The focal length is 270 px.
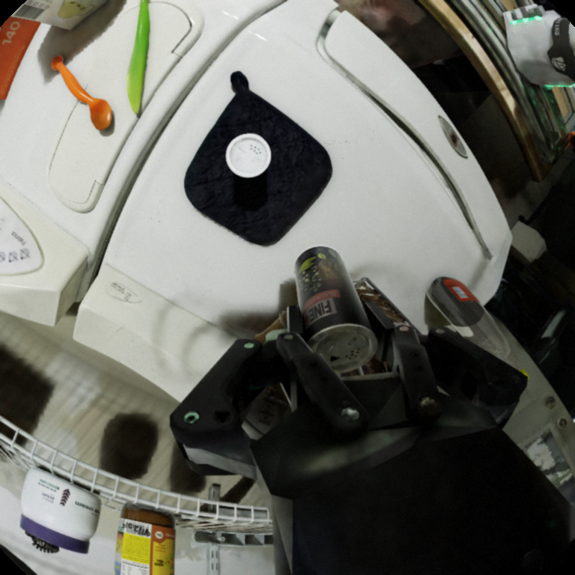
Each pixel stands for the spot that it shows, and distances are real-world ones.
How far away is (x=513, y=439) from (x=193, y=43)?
73.71 inches

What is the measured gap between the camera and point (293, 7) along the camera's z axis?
21.8 cm

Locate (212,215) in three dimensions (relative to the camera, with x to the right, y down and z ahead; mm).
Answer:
(-99, -95, 335)

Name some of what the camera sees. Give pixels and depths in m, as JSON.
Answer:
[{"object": "black pot holder", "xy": [265, 215], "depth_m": 0.338}, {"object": "white jar", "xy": [71, 498], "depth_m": 0.154}]

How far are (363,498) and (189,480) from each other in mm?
682

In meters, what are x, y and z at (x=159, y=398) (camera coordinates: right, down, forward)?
(-0.346, 0.299, 0.621)

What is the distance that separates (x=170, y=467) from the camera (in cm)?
49.6

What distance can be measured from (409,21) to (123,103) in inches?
55.11

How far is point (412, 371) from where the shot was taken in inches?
3.34

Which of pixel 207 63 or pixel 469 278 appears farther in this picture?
pixel 469 278

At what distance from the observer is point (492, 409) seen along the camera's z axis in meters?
0.073

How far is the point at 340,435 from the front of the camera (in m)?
0.065

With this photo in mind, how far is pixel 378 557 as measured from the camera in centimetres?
2.3

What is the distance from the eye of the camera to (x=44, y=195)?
0.281 m

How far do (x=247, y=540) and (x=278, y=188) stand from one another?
0.721 meters

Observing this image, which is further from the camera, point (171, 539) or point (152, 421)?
point (152, 421)

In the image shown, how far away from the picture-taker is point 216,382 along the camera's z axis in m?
0.090

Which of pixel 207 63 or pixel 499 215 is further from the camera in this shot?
pixel 499 215
